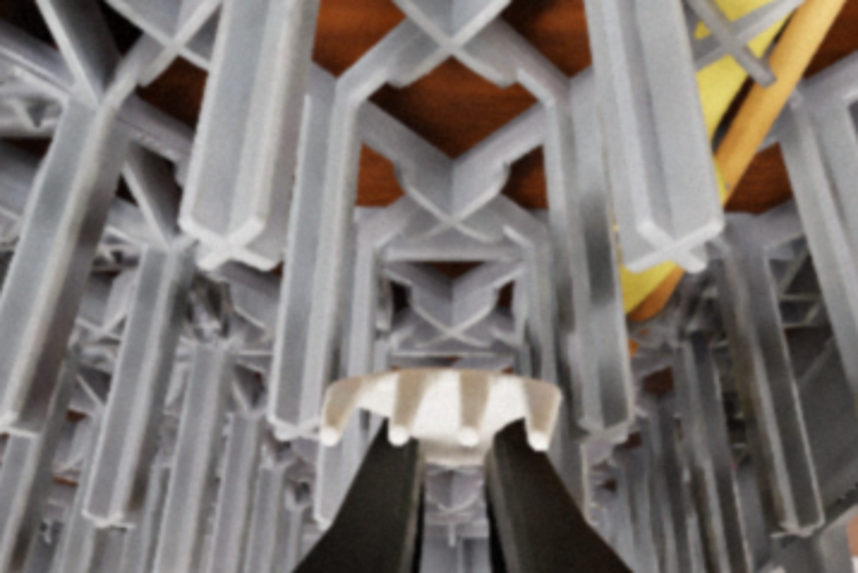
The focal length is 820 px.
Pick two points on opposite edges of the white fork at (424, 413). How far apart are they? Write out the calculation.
Physical span ≈ 1.9 cm
Edges: (323, 406), (553, 424)
Span in the image = sqrt((553 - 323)^2 + (424 - 406)^2) = 231 px
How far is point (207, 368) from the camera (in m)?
0.269
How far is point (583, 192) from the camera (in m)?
0.168
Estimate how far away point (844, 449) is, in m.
0.258
